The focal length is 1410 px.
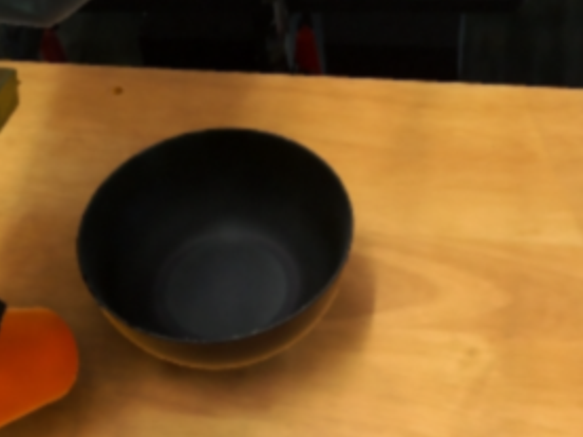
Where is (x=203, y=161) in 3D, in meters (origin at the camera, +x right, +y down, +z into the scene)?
(-0.058, -0.038, 0.933)

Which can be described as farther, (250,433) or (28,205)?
(28,205)

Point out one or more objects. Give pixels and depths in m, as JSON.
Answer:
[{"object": "black bowl", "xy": [170, 237], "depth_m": 0.936}]

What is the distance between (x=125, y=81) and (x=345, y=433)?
0.350 m

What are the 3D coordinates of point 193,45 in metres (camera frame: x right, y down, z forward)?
(-0.134, -0.237, 1.925)

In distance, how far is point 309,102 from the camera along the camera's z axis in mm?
1022

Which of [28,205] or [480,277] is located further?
[28,205]

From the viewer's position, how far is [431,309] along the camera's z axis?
35.20 inches

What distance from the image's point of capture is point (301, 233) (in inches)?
36.36

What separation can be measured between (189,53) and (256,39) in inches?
6.32

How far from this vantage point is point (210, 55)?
6.351 ft

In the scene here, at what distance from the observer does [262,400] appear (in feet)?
2.825

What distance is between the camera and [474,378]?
858 millimetres

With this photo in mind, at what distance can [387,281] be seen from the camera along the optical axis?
911 mm

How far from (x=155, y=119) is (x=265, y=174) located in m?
0.131

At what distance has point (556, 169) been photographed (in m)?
0.960

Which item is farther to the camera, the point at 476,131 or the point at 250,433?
the point at 476,131

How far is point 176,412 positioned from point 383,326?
5.51 inches
